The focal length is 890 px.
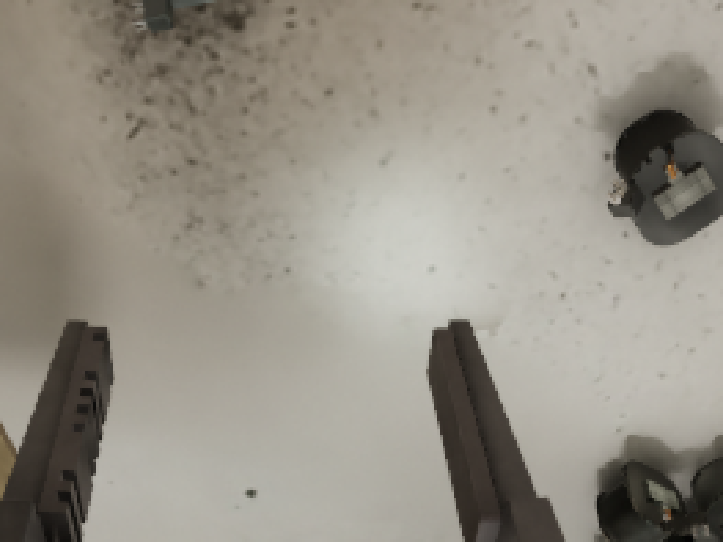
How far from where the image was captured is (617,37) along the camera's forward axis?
24.0 centimetres

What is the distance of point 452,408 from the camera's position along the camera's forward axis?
0.457ft

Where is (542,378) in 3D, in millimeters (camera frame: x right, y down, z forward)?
(63, 38, 308)

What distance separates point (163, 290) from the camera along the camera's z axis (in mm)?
284

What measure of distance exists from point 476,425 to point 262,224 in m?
0.15

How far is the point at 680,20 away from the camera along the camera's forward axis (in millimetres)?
238

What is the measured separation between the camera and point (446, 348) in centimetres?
15.1

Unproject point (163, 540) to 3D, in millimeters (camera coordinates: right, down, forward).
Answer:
(-79, 113, 354)

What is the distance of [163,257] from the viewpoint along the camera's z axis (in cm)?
27.7

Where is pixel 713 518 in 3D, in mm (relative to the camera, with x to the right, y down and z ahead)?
(137, 99, 324)

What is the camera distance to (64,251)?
0.28 metres

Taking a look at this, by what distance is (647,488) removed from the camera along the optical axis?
319 mm

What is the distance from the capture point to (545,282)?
285mm
